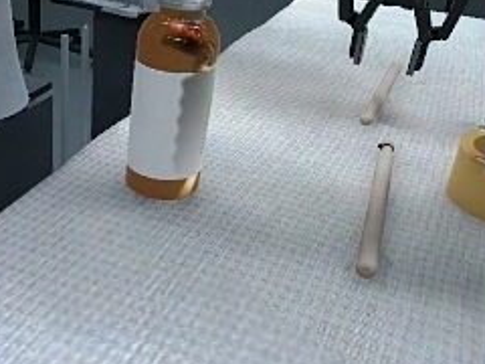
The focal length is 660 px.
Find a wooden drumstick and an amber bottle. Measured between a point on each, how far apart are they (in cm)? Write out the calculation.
Wooden drumstick: at (368, 239), depth ≈ 48.8 cm
Amber bottle: at (166, 172), depth ≈ 52.6 cm
Gap across the image ≈ 15.7 cm
Depth gap = 52.6 − 48.8 = 3.8 cm
Total distance = √(gap across the image² + depth gap²) = √(15.7² + 3.8²) = 16.2 cm
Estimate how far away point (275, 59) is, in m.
0.89
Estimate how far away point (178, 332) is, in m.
0.40
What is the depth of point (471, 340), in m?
0.41
